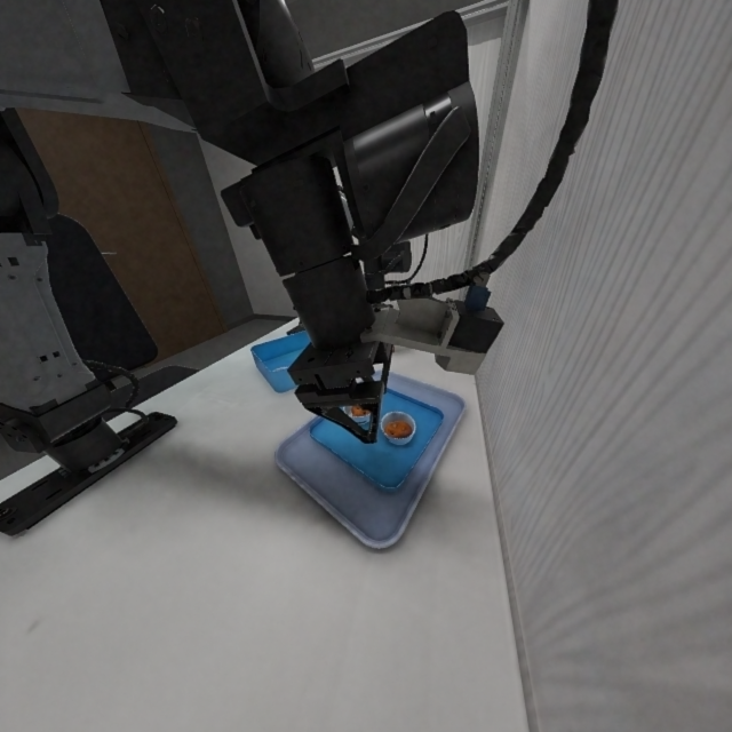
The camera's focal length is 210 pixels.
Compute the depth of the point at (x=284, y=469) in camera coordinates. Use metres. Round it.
I'd say 0.31 metres.

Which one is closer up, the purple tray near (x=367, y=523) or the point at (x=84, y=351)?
The purple tray near (x=367, y=523) is closest.

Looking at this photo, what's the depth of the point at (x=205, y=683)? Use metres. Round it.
The depth is 0.17 metres.

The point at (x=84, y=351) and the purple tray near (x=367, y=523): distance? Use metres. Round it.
It comes to 1.35 metres.

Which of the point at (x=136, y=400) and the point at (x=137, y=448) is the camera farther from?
The point at (x=136, y=400) is farther.

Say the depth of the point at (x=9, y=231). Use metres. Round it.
Estimated at 0.18 metres.

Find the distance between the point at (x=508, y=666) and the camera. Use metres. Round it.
Roughly 0.17 metres from the viewpoint.

